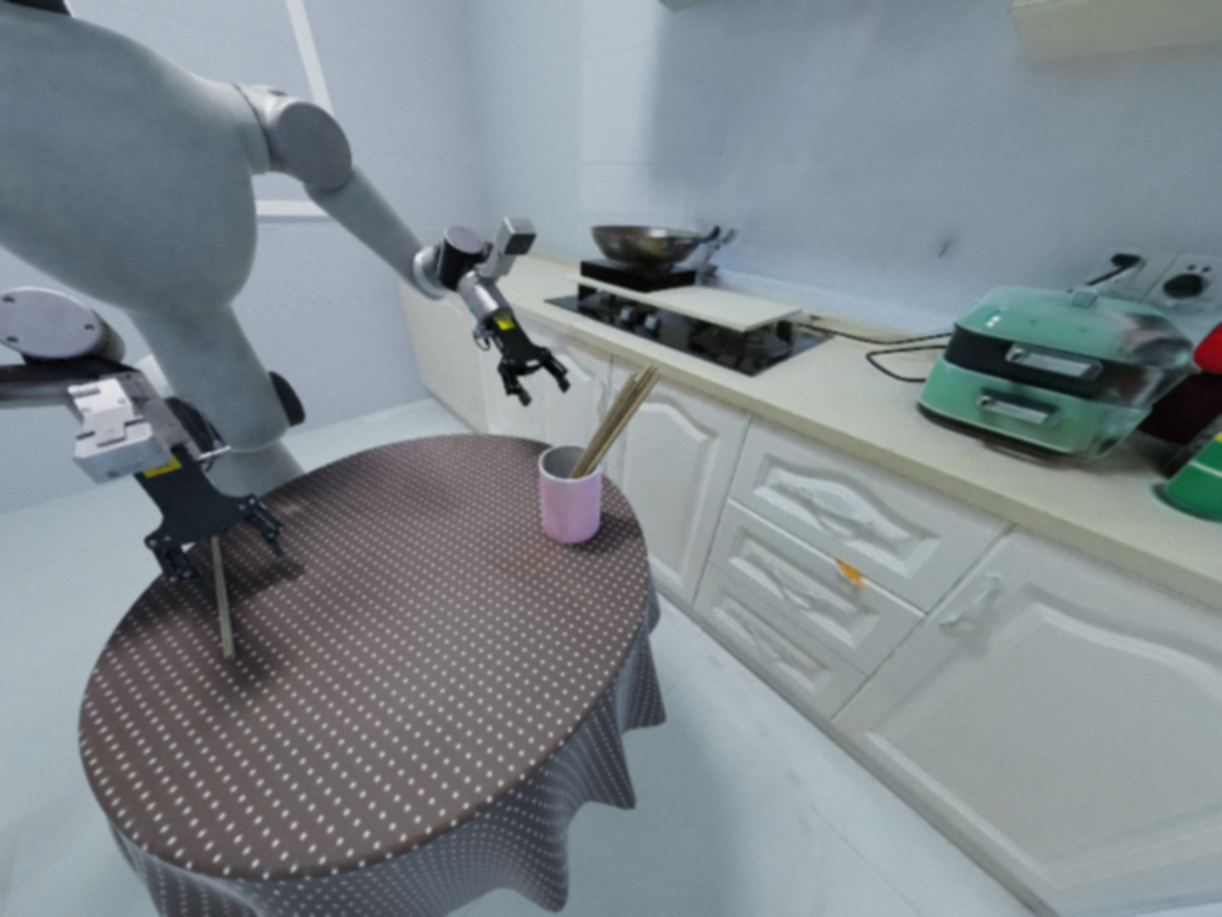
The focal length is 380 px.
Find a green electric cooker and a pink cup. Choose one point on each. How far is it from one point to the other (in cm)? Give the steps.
Green electric cooker: at (1050, 376), depth: about 56.1 cm
Pink cup: at (560, 497), depth: about 48.3 cm
Gap in the image plane: about 73.0 cm
Depth gap = 56.1 - 48.3 = 7.8 cm
Distance = sqrt(gap in the image plane^2 + depth gap^2) = sqrt(73.0^2 + 7.8^2) = 73.4 cm
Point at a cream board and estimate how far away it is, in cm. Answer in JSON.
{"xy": [747, 314], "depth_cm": 93.7}
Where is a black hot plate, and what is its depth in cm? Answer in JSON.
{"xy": [659, 280], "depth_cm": 109.1}
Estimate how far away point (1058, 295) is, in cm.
66.9
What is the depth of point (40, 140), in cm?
37.3
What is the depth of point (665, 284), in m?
1.116
